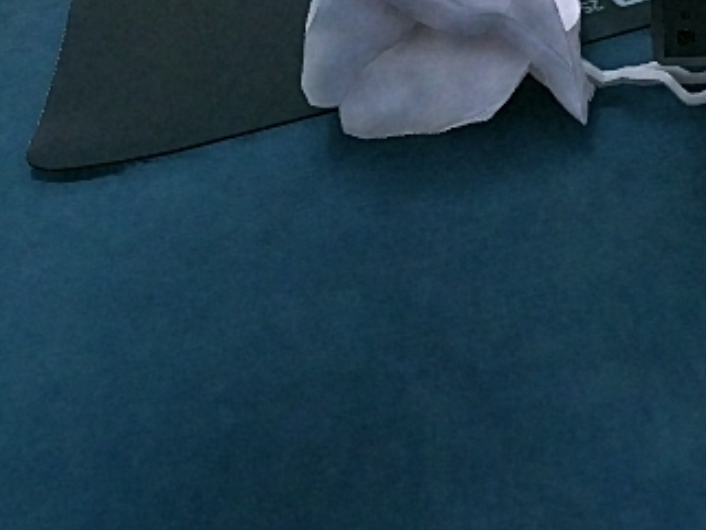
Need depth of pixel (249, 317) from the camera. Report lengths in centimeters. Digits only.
33.0
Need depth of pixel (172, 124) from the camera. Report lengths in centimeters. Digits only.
43.0
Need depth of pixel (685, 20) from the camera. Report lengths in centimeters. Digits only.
29.8
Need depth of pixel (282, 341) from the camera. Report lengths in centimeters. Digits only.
31.8
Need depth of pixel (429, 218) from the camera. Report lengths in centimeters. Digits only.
34.6
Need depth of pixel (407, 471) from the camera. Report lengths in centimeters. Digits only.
27.0
